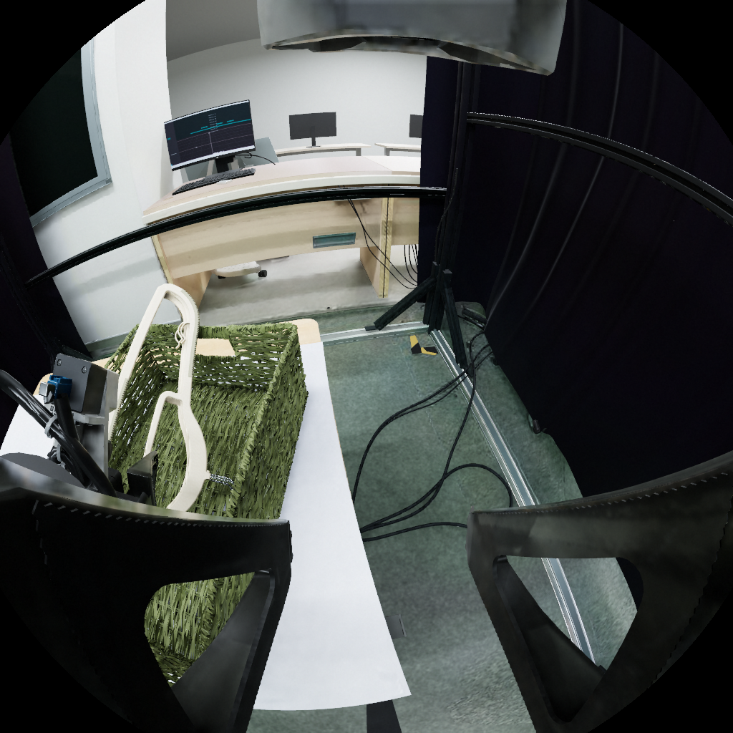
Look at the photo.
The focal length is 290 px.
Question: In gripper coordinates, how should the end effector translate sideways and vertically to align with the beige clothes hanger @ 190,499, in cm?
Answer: 18.7 left, then 6.9 down

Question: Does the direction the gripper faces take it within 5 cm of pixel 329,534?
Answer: No

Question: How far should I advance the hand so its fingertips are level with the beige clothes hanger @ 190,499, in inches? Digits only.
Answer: 7.4

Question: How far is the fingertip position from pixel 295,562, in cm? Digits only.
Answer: 25.3

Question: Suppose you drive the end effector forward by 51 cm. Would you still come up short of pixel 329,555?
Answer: No

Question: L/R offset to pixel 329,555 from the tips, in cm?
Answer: 4.2 left

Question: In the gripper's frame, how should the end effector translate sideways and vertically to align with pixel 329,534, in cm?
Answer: 4.3 left, then 10.5 down

